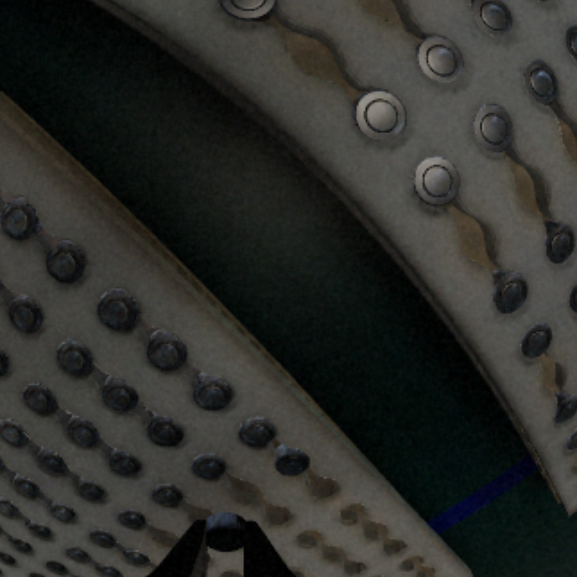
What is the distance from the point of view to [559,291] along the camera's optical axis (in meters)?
0.106

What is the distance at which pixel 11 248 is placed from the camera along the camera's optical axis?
9.8cm

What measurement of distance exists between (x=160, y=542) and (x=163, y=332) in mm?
99

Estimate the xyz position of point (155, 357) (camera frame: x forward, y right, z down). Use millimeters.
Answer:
(113, -39, 19)

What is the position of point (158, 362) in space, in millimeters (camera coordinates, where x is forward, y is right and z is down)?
(114, -38, 21)

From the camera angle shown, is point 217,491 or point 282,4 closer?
point 282,4

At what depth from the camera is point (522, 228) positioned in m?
0.098

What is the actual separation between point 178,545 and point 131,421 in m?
0.055

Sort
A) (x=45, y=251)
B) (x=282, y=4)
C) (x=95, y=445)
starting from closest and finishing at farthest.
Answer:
(x=282, y=4)
(x=45, y=251)
(x=95, y=445)

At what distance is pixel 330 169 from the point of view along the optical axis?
90 mm

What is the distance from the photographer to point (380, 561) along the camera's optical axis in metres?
0.159

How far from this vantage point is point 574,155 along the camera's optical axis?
98mm

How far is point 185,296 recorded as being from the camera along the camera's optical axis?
0.358 feet

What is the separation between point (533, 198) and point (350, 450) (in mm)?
101

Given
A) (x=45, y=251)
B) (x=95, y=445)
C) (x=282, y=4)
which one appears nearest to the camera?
(x=282, y=4)

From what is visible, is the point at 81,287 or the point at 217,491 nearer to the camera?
the point at 81,287

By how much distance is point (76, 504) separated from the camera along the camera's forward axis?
129 millimetres

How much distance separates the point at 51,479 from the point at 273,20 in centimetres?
16.5

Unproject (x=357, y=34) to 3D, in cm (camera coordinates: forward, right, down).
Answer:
(8.0, 1.7, -5.8)

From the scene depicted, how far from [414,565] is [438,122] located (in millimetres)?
202

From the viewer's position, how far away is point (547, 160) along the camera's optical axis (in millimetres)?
93

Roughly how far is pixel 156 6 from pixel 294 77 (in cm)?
3.4

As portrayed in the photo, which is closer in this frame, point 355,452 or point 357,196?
point 357,196
